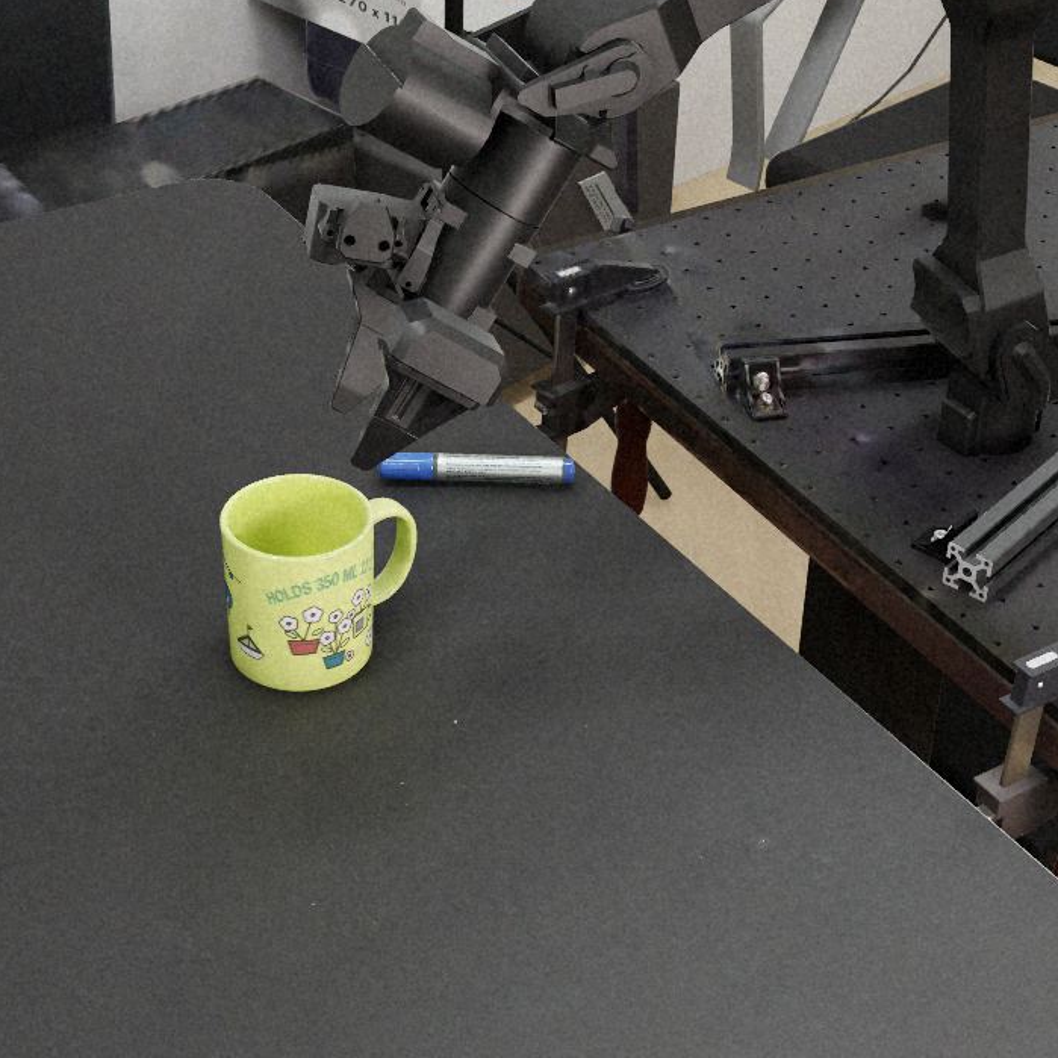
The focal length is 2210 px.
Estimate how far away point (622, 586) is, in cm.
138.1
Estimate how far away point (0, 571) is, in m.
1.36
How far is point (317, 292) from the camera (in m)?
1.67
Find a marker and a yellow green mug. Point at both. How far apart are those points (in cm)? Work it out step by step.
Marker: at (445, 463), depth ≈ 145.5 cm
Yellow green mug: at (311, 569), depth ≈ 122.9 cm
Difference across the image ≈ 8.1 cm
Depth difference = 145.5 - 122.9 = 22.6 cm
Distance = √(difference across the image² + depth difference²) = √(8.1² + 22.6²) = 24.0 cm
